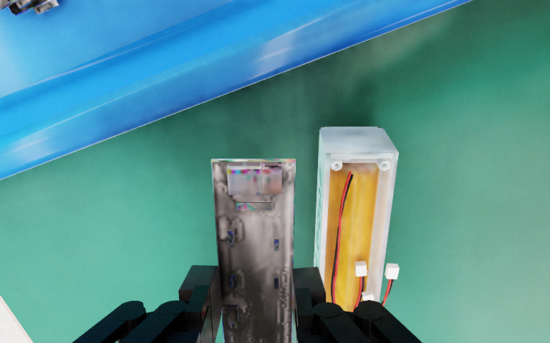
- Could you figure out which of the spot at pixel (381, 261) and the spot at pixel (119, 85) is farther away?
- The spot at pixel (381, 261) is deeper.
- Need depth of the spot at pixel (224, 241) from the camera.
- About 12.8cm.
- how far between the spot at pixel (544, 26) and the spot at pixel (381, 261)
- Roughly 11.4cm in a straight line.
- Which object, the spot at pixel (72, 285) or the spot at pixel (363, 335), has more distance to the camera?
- The spot at pixel (72, 285) sits farther back.
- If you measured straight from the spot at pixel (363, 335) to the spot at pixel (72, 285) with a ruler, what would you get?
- Approximately 18.8cm.
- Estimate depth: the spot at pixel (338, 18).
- The camera is 12.9cm from the spot at pixel (338, 18).
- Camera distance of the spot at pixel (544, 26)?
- The depth is 17.3cm.
